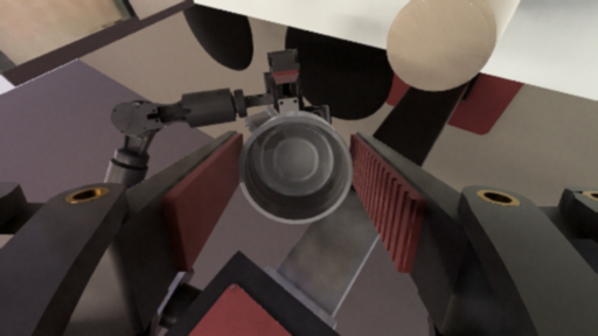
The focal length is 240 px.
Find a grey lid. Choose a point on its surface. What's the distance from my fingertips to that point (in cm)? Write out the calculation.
Where the fingertips would meet: pixel (296, 153), depth ≈ 12.3 cm
Grey lid: pixel (290, 163), depth ≈ 13.7 cm
Ahead = object depth - fingertip depth = 13.7 - 12.3 = 1.4 cm
Right of the fingertips ≈ -0.4 cm
Down from the fingertips ≈ 0.5 cm
Distance = √(ahead² + right² + down²) = √(1.4² + (-0.4)² + 0.5²) = 1.5 cm
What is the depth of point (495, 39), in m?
0.120
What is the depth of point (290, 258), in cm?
51.0
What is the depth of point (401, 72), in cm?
15.9
